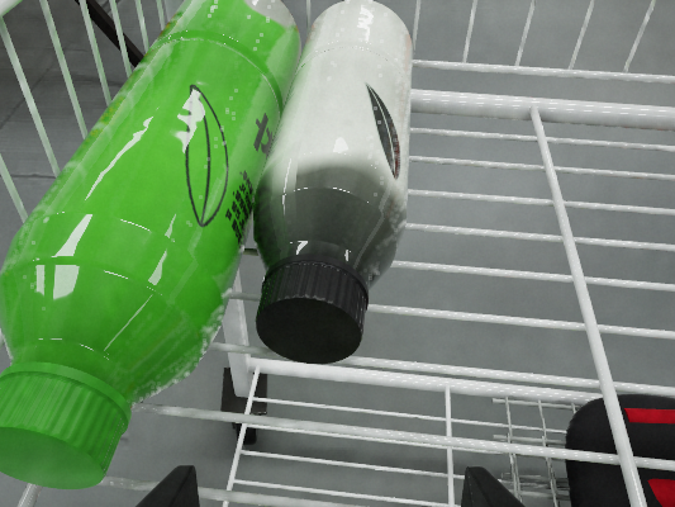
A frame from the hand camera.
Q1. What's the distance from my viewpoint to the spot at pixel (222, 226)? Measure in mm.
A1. 169

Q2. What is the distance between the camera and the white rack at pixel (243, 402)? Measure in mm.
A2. 528

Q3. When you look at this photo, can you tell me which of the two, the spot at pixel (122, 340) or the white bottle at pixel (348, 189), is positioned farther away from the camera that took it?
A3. white bottle at pixel (348, 189)

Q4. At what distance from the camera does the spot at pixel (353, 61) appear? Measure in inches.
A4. 8.9

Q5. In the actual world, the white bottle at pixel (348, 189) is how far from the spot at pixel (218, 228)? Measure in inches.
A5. 1.6

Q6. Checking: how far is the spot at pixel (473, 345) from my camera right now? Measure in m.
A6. 0.651

